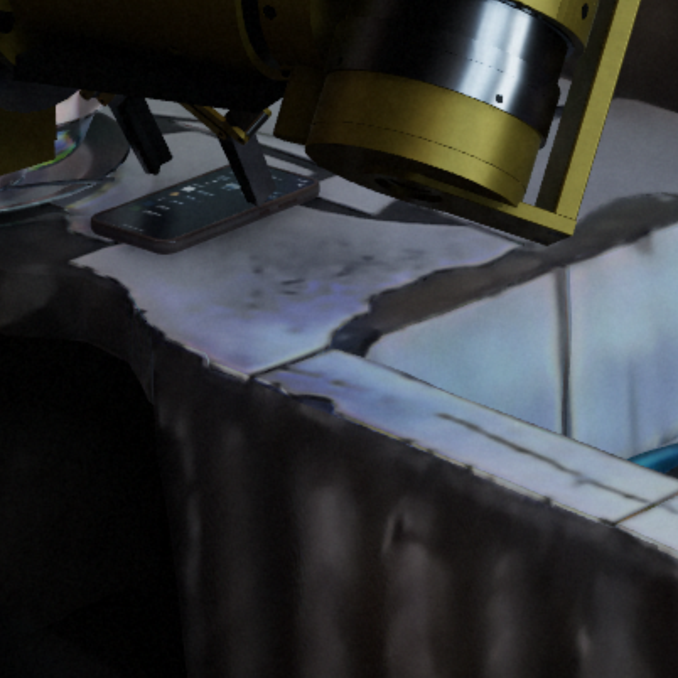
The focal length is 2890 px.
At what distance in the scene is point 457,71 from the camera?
1153 mm

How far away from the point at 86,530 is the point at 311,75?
1.772 metres

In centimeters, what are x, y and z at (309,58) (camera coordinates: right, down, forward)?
(-1.2, -11.8, 121.4)

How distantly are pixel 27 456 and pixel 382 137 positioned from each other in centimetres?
175.3

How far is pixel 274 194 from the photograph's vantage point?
214.2 centimetres

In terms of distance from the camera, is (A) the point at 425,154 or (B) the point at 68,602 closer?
(A) the point at 425,154

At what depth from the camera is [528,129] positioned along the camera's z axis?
1.174 meters

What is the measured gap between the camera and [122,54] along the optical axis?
1.287 m

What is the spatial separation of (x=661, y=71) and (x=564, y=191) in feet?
3.898

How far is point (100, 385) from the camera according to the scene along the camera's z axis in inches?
114.53

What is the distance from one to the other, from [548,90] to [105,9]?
0.662 ft

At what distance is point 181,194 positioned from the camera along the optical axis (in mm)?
2144

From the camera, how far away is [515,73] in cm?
116.2

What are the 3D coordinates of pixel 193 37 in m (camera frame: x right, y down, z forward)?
(-0.062, -0.128, 1.231)

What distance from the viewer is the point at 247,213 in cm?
210.6

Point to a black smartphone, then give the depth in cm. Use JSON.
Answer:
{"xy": [221, 209], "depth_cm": 211.3}
